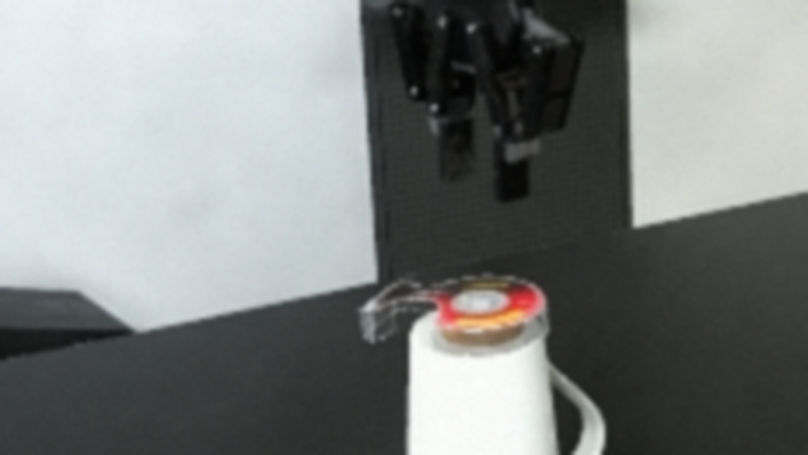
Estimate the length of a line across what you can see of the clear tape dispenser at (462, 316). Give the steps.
Actual size ≈ 9.4 cm
Opposite edges: (360, 316), (545, 316)
Size in pixels = 545 - 360 = 185 px
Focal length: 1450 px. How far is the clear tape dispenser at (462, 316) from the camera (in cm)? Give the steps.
Distance = focal length * actual size / size in pixels = 1450 * 9.4 / 185 = 73.7 cm
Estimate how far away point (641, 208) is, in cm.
170.2
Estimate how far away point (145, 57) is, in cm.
146.2
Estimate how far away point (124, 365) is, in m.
1.024
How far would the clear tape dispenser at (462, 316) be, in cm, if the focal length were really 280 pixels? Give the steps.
Distance = focal length * actual size / size in pixels = 280 * 9.4 / 185 = 14.2 cm
